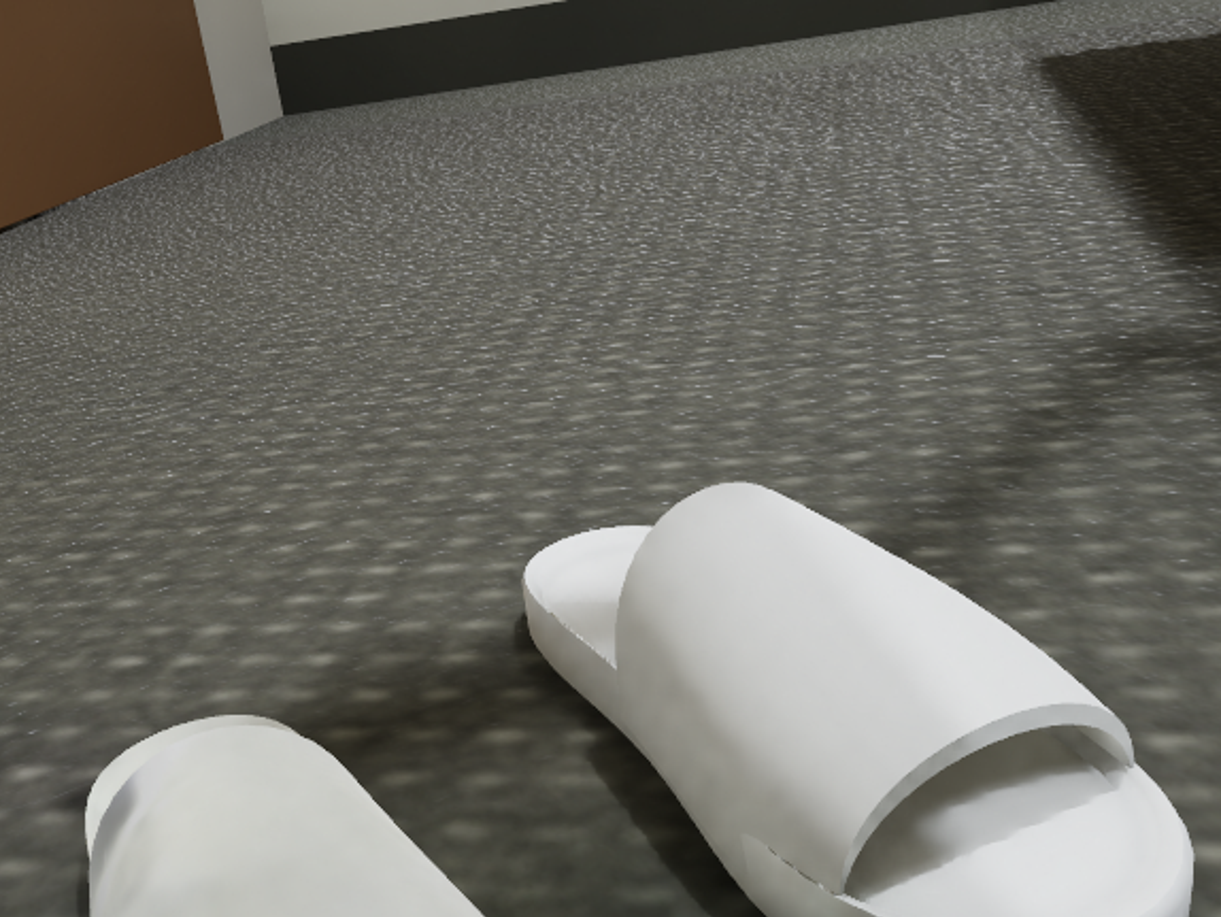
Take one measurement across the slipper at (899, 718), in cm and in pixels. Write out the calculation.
Real size: about 9.6 cm
Endpoints: (736, 882), (999, 619)
Size in the image = sqrt((999 - 736)^2 + (882 - 619)^2) = 372 px
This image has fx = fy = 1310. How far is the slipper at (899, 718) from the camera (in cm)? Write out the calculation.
Depth = focal length * real size / size in the image = 1310 * 9.6 / 372 = 33.8 cm
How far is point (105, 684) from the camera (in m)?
0.517
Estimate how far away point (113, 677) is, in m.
0.521
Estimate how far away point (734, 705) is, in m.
0.337
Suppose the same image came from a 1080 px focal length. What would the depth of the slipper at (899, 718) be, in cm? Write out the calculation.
Depth = focal length * real size / size in the image = 1080 * 9.6 / 372 = 27.9 cm
